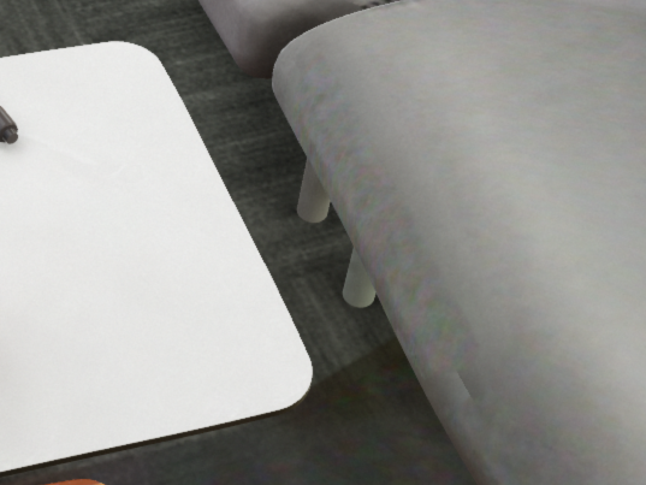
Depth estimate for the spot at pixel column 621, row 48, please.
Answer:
about 5.4 ft
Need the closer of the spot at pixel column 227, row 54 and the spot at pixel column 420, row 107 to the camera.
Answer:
the spot at pixel column 420, row 107
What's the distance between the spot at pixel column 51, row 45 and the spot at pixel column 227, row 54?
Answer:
about 0.8 ft
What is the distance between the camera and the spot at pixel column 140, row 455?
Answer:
about 5.8 ft
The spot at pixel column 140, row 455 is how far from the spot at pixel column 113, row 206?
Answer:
about 2.2 ft
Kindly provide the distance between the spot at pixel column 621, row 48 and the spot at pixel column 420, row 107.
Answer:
about 0.7 ft
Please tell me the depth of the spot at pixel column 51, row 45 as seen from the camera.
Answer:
about 7.2 ft
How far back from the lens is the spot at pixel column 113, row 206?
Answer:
about 3.8 ft
